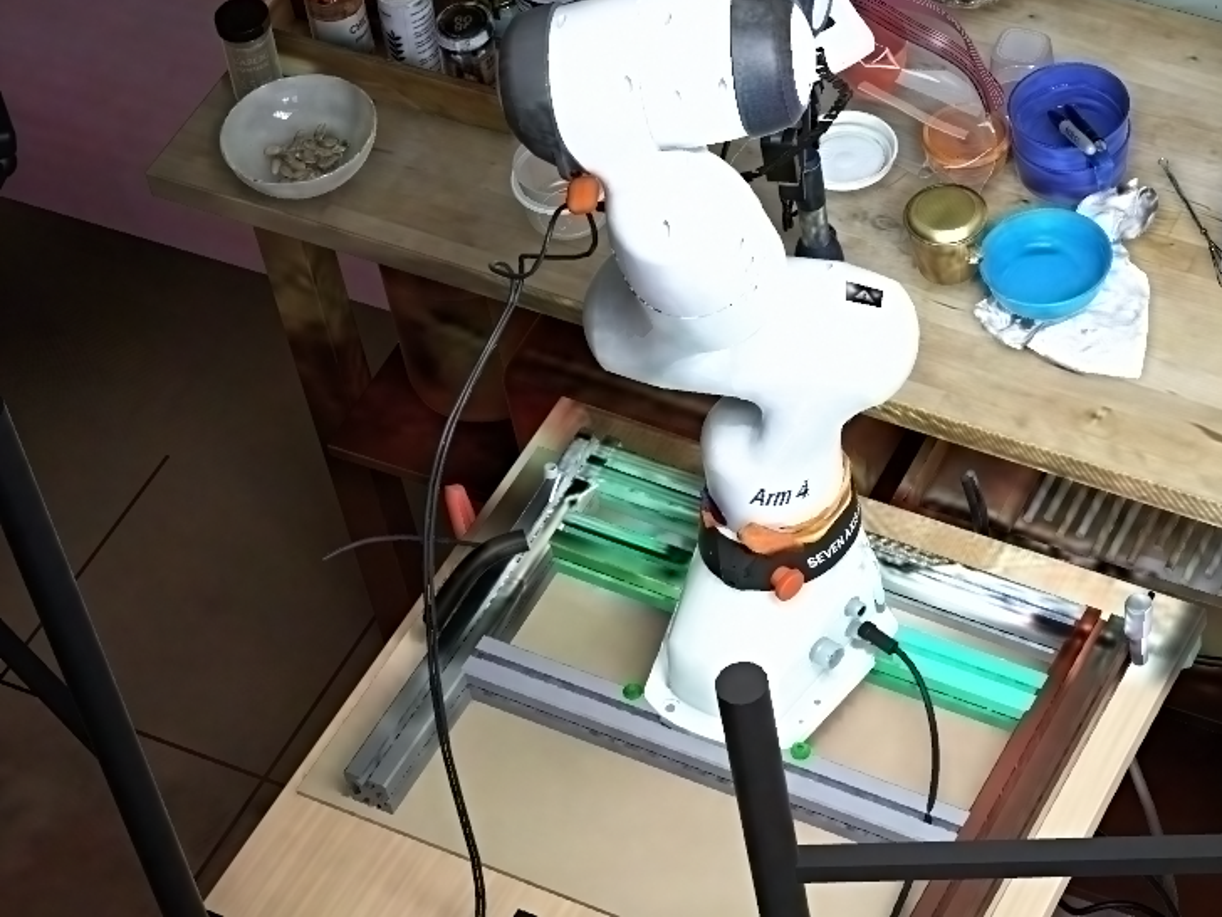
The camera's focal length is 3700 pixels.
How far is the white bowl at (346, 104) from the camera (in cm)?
350.9
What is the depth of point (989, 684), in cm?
294.7
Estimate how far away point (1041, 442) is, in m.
3.106
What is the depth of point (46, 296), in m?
4.585
